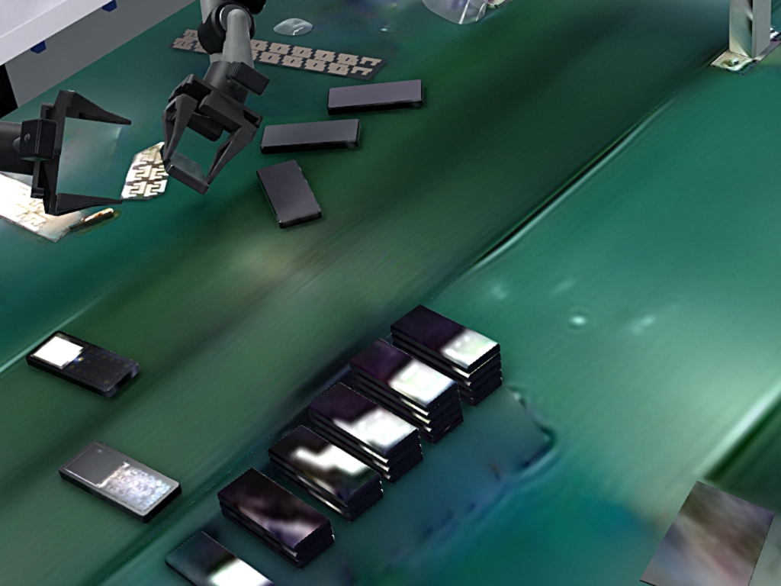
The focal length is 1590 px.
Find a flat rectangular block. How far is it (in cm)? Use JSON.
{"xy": [351, 133], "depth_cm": 200.9}
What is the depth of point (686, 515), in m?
1.443
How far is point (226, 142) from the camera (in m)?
1.889
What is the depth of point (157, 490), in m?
1.539
